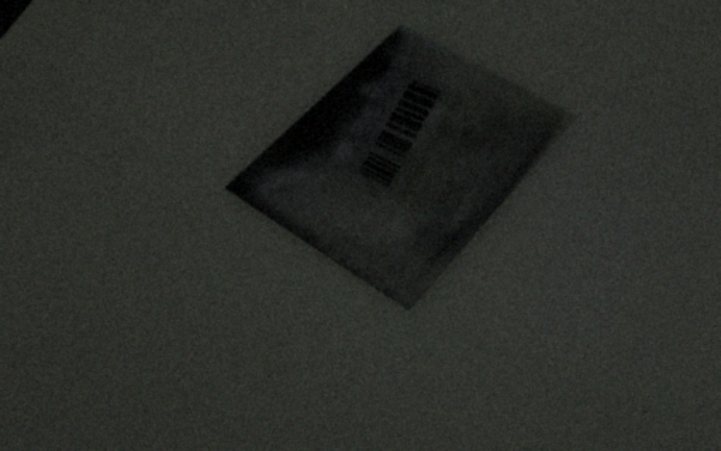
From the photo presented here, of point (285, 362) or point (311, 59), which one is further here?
point (311, 59)

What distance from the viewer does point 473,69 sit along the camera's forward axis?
366 mm

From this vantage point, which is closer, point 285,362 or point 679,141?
point 285,362

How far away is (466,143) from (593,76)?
74 mm

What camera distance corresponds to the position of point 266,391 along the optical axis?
0.289 metres

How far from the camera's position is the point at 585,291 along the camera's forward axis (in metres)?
0.306

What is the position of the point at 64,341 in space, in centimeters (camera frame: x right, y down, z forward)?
(-11.1, 4.3, 30.3)

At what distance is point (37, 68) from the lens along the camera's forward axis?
38.4 centimetres

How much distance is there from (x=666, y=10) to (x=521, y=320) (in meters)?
0.185

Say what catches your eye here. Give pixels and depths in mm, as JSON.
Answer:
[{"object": "small packet", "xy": [356, 169], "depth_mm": 334}]

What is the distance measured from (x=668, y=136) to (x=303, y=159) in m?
0.155

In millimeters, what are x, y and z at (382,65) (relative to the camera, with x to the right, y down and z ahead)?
(10, -73, 370)

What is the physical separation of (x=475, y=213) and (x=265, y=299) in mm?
89

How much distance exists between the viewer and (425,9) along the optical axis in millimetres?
395

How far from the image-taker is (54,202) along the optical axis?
1.114 ft

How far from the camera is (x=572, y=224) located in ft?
1.058

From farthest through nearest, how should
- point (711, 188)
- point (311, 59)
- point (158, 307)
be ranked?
point (311, 59), point (711, 188), point (158, 307)

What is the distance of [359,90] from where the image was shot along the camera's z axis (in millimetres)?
362
